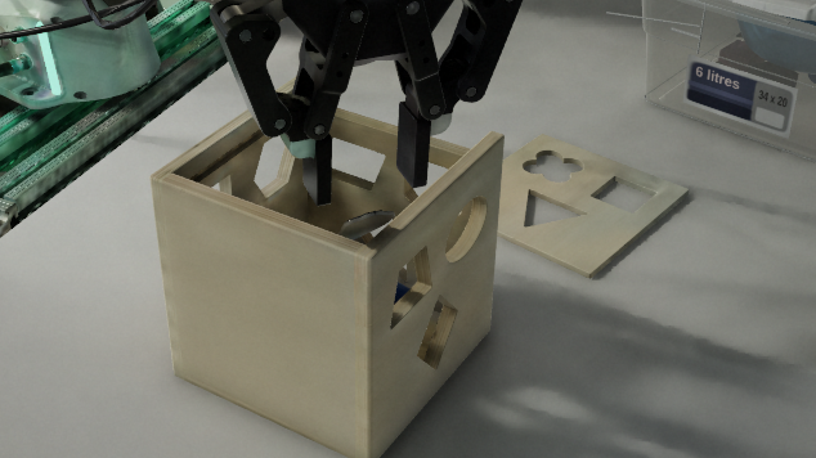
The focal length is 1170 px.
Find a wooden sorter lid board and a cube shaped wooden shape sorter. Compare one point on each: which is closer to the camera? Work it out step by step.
Wooden sorter lid board: at (565, 246), depth: about 79.6 cm
Cube shaped wooden shape sorter: at (366, 364), depth: about 59.8 cm
Comparison: 59.8 < 79.6
Closer to the camera: cube shaped wooden shape sorter
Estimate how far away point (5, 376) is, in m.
0.708
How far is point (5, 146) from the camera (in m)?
1.115
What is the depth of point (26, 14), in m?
1.124
